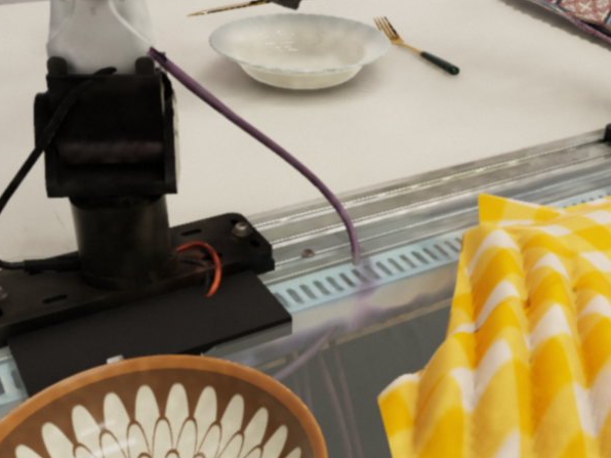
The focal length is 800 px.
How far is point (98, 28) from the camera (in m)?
0.483
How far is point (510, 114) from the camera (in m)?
0.890
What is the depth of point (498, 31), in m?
1.157
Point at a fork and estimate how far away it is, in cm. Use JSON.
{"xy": [455, 70], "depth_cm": 97.8}
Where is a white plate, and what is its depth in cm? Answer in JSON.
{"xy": [304, 61], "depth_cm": 98.3}
